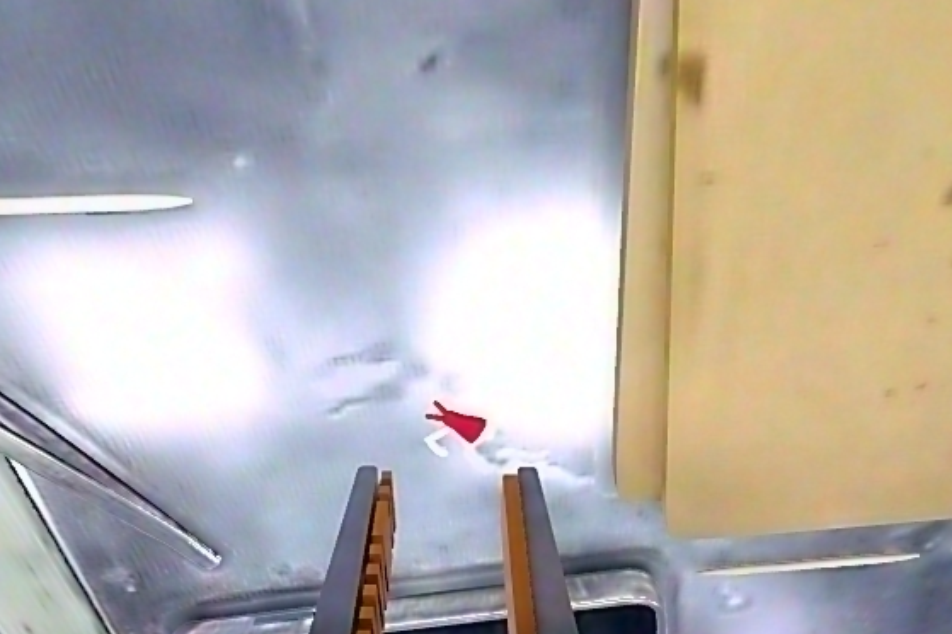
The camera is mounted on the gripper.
Measured against the claw, the wooden toothpick @ (82,207) lies left.
Relative to the end effector, the metal tweezers falls on the left.
To aim the arm at the spot at (728,164), jog it 5.3 cm right and 6.3 cm up.
